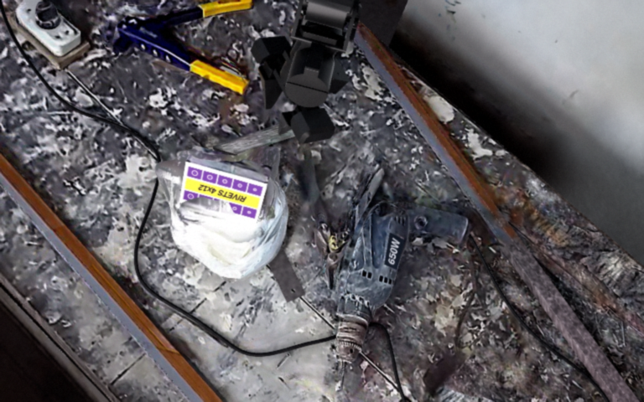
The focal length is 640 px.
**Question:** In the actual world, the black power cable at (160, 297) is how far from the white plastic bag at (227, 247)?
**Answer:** 12.7 cm

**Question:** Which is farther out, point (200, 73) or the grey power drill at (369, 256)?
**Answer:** Point (200, 73)

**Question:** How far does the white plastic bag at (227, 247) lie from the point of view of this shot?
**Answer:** 91.1 cm

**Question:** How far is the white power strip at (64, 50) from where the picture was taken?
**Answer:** 105.6 cm

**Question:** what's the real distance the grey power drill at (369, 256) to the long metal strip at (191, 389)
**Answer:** 31.5 cm

